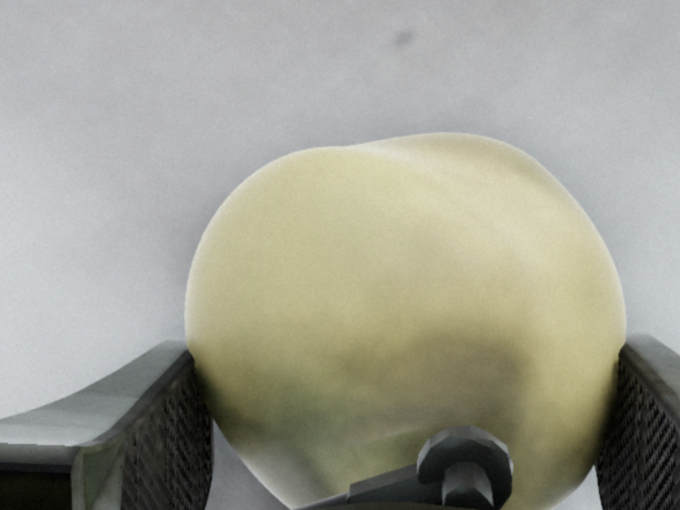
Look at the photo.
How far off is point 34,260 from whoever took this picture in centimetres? 22.1 centimeters
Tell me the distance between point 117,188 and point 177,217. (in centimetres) 1.2 centimeters
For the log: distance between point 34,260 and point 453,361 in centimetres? 9.3 centimeters
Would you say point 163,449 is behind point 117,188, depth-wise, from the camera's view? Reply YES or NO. NO
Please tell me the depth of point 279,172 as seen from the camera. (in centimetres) 16.5 centimeters
